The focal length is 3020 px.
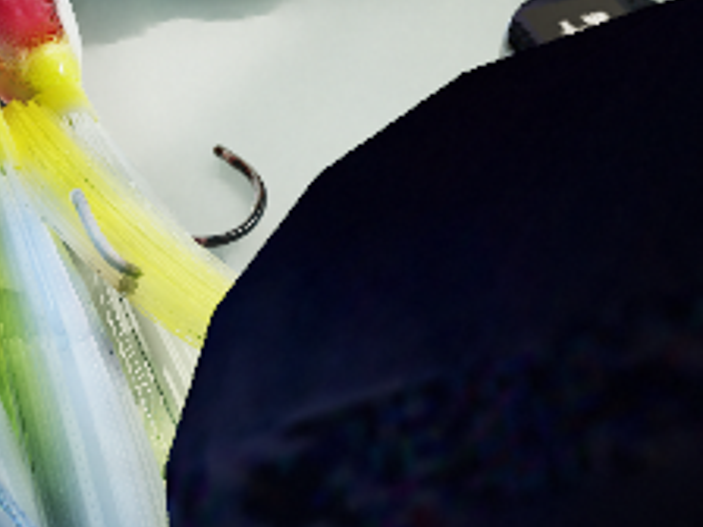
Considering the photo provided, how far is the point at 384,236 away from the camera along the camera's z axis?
0.182 m

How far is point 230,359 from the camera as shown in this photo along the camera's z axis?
0.180 metres

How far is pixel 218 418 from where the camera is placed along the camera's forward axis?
177 millimetres

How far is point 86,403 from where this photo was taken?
33.5 centimetres

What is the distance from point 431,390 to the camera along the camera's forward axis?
0.175 m

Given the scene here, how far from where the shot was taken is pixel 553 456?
17.2 centimetres

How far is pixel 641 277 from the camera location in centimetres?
17.6

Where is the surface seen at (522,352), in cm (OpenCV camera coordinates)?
(1.0, 0.5, 17.5)

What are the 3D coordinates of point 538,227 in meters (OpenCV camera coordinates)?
(0.011, -0.002, 0.180)

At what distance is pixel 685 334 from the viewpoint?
0.568 ft

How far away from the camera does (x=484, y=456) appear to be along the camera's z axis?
0.173 m

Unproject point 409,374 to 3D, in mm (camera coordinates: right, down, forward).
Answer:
(3, 6, 175)
